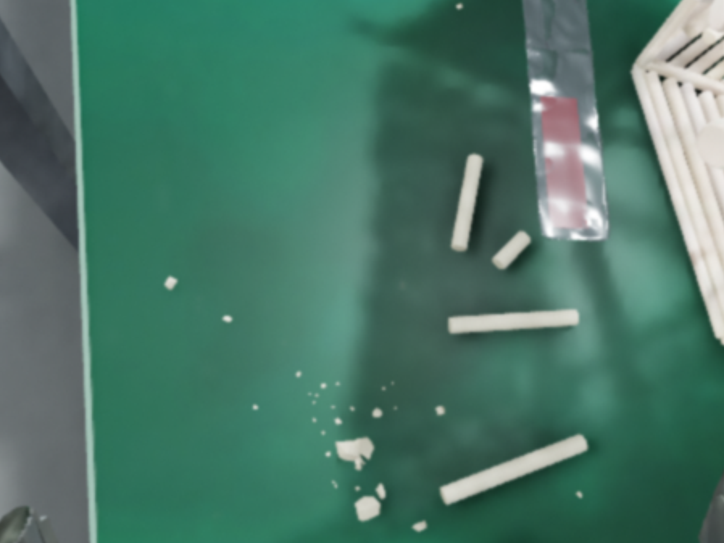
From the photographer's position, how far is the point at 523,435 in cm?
19.6

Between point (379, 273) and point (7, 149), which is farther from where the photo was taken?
point (7, 149)

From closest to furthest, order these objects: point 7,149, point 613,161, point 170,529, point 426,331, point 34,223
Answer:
point 170,529 → point 426,331 → point 613,161 → point 7,149 → point 34,223

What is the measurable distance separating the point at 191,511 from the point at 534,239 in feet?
0.402

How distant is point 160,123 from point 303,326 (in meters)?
0.076

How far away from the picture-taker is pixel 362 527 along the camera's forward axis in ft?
0.607

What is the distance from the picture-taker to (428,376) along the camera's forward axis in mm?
199

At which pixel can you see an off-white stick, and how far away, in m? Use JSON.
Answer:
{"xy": [460, 485], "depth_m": 0.186}

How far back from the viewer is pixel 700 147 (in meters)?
0.070

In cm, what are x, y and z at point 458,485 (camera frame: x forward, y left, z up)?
(18.6, -2.5, -5.5)

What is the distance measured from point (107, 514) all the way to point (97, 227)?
0.078 meters

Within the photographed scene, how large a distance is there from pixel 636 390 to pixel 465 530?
6.3cm

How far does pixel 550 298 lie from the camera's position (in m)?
0.209

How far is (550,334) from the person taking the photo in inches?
8.09

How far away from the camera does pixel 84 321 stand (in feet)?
0.641

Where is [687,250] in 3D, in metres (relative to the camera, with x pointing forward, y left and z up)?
(0.217, -0.099, 0.006)

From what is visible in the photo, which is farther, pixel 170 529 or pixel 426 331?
pixel 426 331

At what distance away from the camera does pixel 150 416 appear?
0.189 metres

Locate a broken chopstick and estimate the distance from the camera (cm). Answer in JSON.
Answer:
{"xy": [463, 219], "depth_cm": 20.9}
